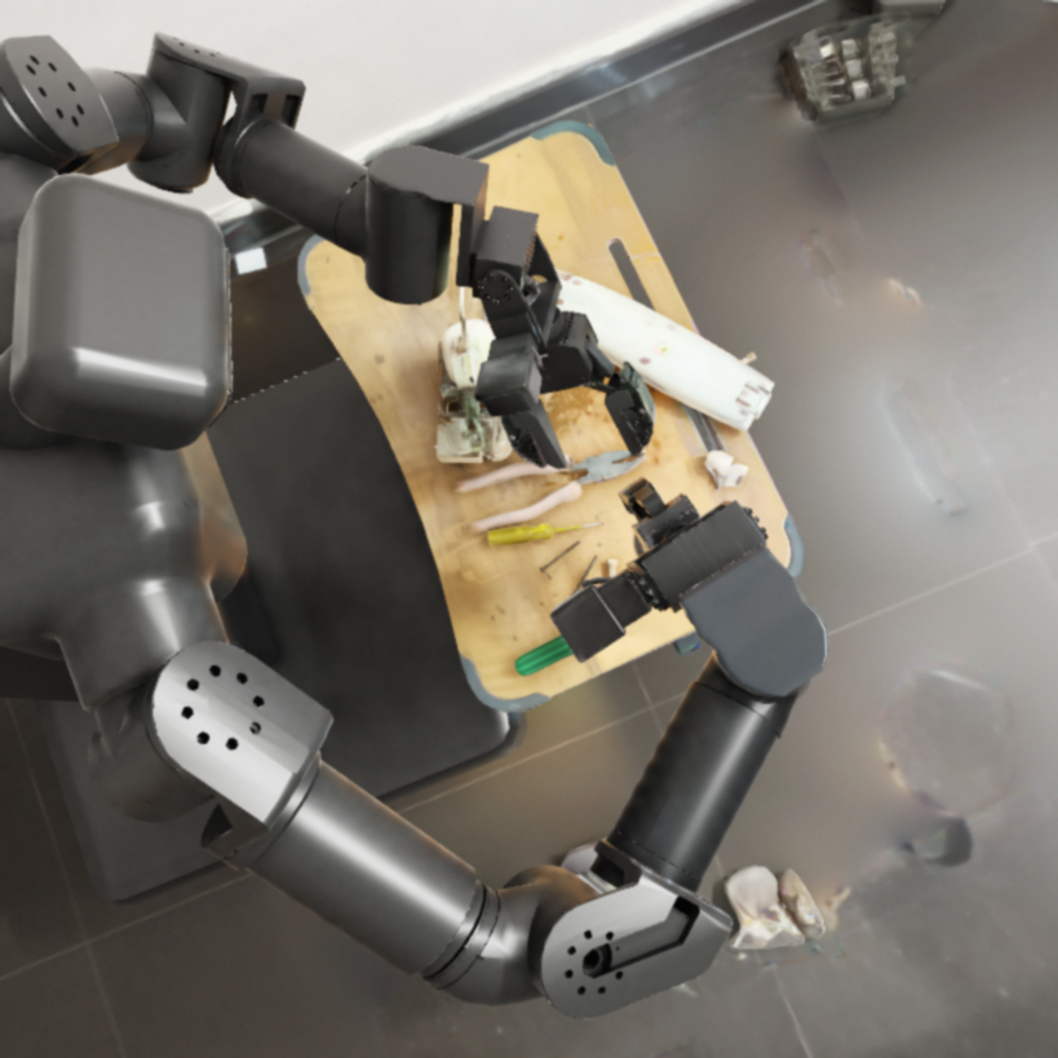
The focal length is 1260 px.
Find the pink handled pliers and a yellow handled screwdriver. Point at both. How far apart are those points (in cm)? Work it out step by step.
Pink handled pliers: at (605, 473), depth: about 136.4 cm
Yellow handled screwdriver: at (510, 535), depth: about 136.2 cm
Offset in the image plane: about 12.2 cm
Depth offset = 136.4 - 136.2 = 0.2 cm
Straight-line distance = sqrt(offset in the image plane^2 + depth offset^2) = sqrt(12.2^2 + 0.2^2) = 12.2 cm
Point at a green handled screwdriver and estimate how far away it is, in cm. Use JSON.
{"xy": [535, 657], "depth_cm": 133.4}
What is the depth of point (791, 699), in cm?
92.4
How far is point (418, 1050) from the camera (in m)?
1.796
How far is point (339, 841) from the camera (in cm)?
81.1
